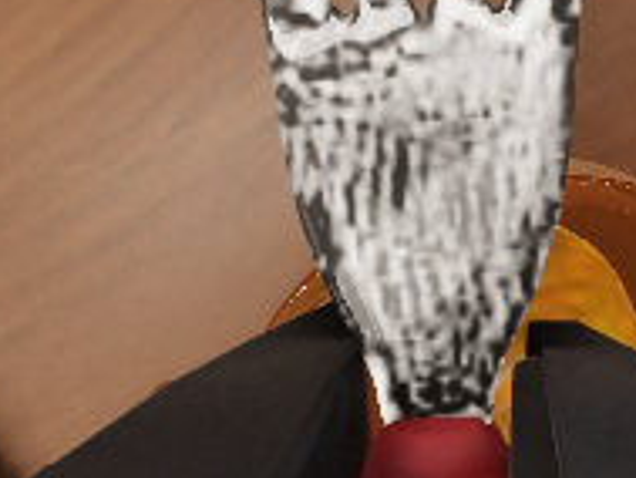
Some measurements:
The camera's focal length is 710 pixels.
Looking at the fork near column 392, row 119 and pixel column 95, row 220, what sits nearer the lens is the fork near column 392, row 119.
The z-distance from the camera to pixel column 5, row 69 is 138 mm.
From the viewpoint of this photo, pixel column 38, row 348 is 151 mm away.
